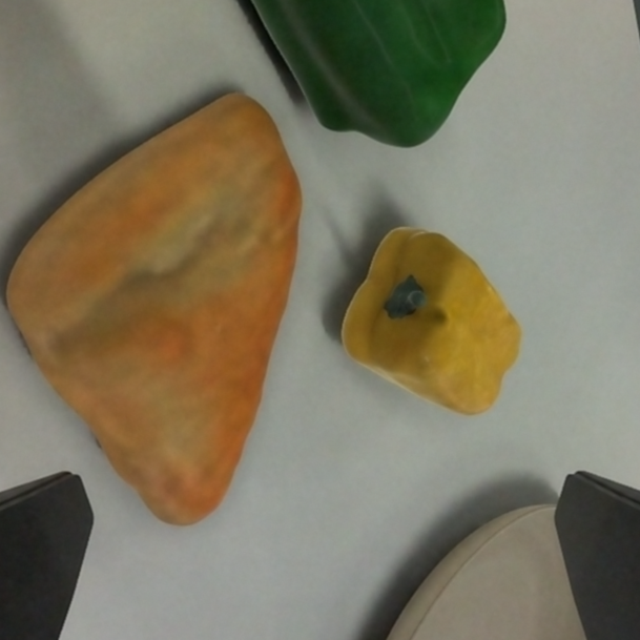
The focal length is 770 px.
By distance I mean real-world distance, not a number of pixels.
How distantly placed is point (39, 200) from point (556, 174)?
0.277 metres

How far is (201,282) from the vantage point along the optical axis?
24.0cm

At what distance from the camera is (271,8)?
244 mm

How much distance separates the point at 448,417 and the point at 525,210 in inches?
4.51

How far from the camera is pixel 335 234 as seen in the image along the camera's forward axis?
12.48 inches

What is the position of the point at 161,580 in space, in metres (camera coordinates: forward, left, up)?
(0.299, 0.062, -0.101)

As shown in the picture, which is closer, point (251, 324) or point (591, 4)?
point (251, 324)

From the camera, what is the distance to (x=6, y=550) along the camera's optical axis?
0.091m

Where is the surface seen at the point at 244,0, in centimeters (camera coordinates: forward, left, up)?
(26.5, 2.5, 10.7)

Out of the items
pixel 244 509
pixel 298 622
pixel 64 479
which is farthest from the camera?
pixel 298 622

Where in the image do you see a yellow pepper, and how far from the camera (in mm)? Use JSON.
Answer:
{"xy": [438, 314], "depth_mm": 288}

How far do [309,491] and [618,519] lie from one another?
0.845ft

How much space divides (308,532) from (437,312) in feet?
0.412

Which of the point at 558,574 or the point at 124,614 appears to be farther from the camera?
the point at 558,574

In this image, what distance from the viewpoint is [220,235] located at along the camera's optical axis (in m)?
0.247

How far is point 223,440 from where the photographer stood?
0.261 meters

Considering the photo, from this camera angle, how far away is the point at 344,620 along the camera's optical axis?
381 millimetres

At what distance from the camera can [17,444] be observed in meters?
0.247
